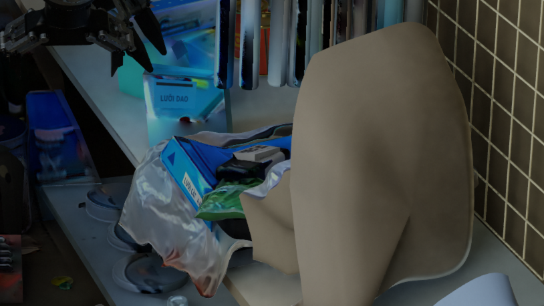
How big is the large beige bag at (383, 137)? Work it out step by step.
True size ≈ 28.6 cm
Endpoints: (378, 296), (387, 26)
Apparent size = √((387 − 378)² + (296 − 26)²) = 270 px
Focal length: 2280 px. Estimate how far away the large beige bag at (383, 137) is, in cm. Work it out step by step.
Distance from the camera = focal length × true size ÷ apparent size = 2280 × 28.6 ÷ 270 = 241.5 cm
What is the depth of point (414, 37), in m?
2.374
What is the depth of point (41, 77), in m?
3.464
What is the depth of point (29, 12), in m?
2.529
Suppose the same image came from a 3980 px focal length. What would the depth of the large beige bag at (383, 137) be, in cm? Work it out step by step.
Distance from the camera = focal length × true size ÷ apparent size = 3980 × 28.6 ÷ 270 = 421.6 cm
